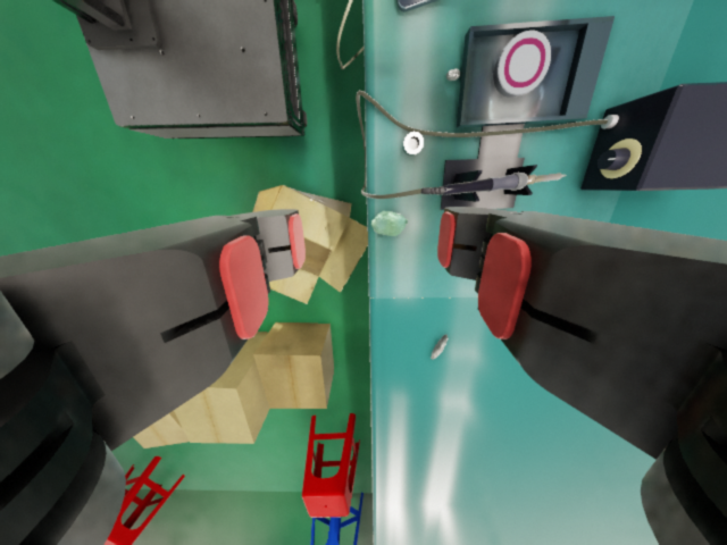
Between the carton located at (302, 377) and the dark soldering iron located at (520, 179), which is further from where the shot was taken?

carton

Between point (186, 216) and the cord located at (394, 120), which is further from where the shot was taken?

point (186, 216)

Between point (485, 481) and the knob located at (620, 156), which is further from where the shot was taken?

point (485, 481)

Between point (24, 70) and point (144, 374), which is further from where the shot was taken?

point (24, 70)

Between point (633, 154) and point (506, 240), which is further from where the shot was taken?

point (633, 154)

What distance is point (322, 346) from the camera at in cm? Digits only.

115.7

